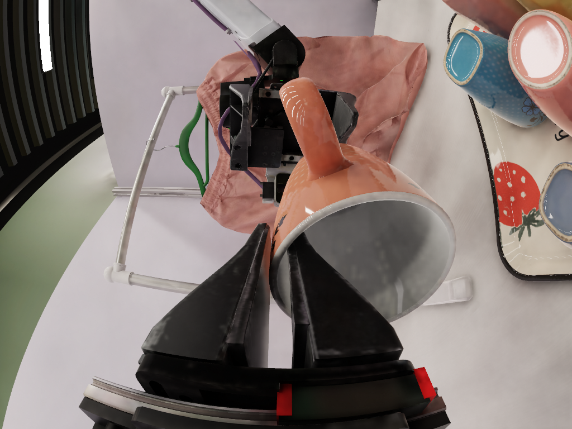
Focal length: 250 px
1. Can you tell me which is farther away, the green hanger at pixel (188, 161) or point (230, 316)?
That's the green hanger at pixel (188, 161).
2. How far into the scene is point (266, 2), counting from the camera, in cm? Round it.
55 centimetres or so.
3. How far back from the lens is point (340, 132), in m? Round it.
Roughly 0.22 metres.
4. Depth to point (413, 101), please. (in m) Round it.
Somewhere near 0.40 metres.
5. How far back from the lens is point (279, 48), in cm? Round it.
The camera is 28 centimetres from point (279, 48).
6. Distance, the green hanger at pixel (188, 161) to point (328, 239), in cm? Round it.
The distance is about 45 centimetres.
